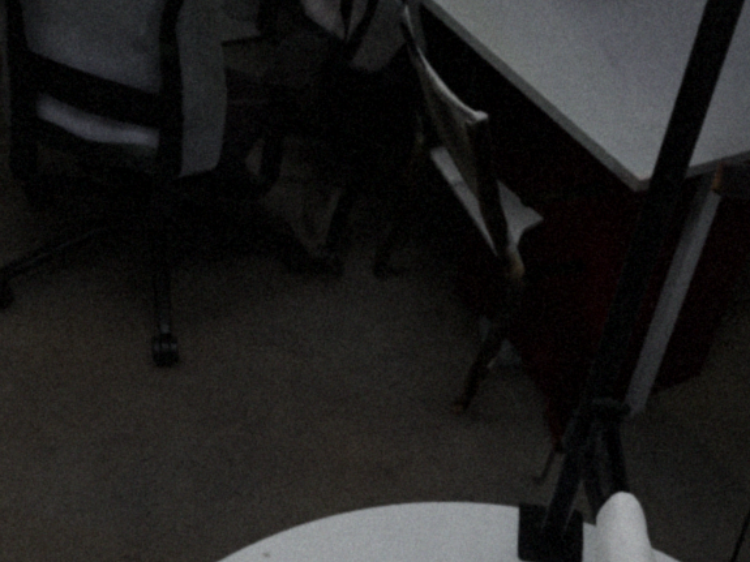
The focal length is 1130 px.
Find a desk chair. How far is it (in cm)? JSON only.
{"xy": [140, 124], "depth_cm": 214.4}
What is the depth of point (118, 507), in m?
2.111
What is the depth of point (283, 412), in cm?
235.0
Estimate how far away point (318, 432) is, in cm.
232.7
